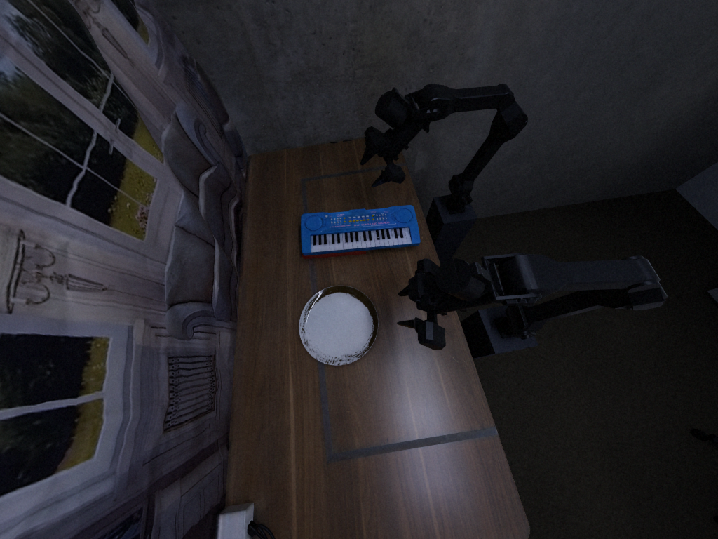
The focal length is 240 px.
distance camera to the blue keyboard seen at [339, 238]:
84.6cm.
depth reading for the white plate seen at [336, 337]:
77.0cm.
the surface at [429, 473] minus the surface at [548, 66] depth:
-40.5cm.
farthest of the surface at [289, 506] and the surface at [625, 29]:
The surface at [625, 29].
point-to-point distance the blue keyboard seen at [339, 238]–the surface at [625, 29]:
141.7cm.
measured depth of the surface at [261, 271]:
88.8cm.
